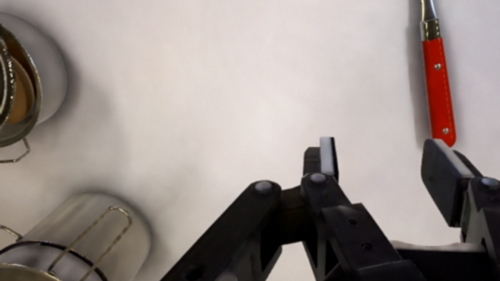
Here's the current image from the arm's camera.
How far is the fingertip position from pixel (207, 146), in millimeters? Digits only.
165
Pixel (96, 202) is to the right of the end effector, true? Return a boolean.
False
How much farther forward along the approach axis is pixel (21, 196) than the fingertips, in millimeters? Digits only.
103
how far left-right is pixel (21, 196) relative to the hand
(in millimeters) Digits only. Positive means right.
-288
Project the fingertip-to-pixel (96, 202) vector onto the approach axis: how long is it, in millimeters? Digits only.
87
